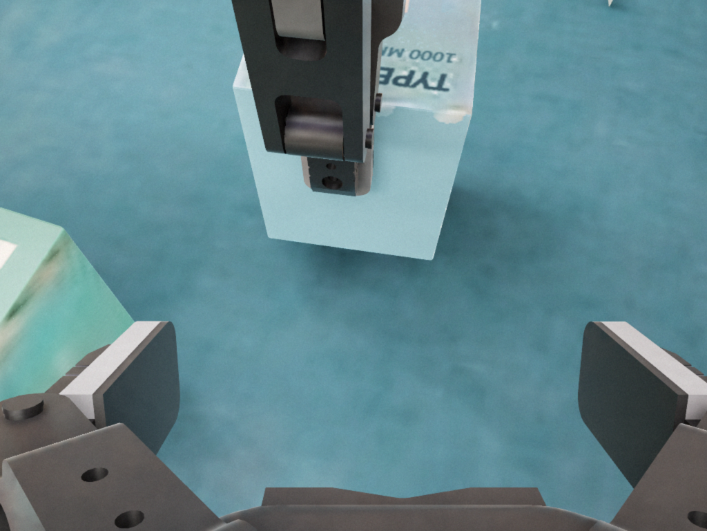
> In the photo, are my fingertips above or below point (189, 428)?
In the photo, the fingertips are above point (189, 428).
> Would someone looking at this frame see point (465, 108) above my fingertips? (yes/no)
Yes.
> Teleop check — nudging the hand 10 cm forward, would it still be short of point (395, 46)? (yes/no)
no
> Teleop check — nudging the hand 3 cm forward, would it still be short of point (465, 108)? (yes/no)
yes
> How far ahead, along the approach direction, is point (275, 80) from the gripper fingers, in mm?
Measured along the approach axis, the fingertips are short of point (275, 80) by 6 mm.
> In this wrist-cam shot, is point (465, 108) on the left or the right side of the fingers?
For alignment with point (465, 108), the direction of travel is right.
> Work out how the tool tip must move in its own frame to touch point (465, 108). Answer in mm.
In the end effector's frame, the offset from the fingertips to point (465, 108) is 26 mm to the right, 53 mm up and 52 mm forward.
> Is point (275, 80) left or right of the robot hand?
In this image, point (275, 80) sits on the gripper's left.
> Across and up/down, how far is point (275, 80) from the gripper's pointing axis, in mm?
In the gripper's frame, pointing the fingers straight at point (275, 80) calls for a shift of 22 mm to the left and 58 mm up.
